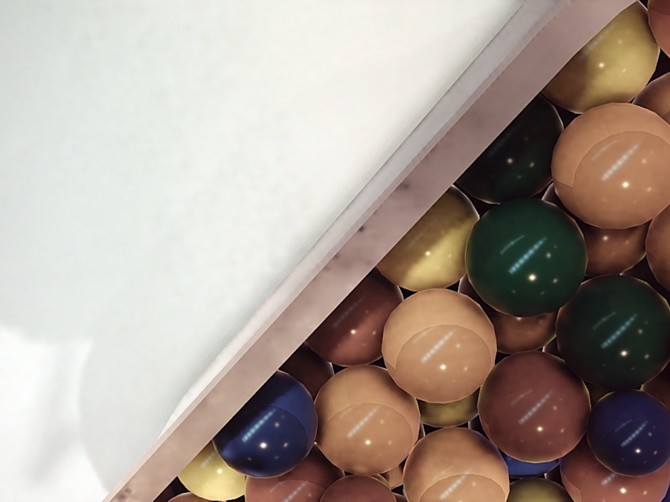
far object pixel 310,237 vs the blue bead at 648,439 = pixel 310,237
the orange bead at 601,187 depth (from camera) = 11.9 centimetres
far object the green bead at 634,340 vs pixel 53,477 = pixel 53,477
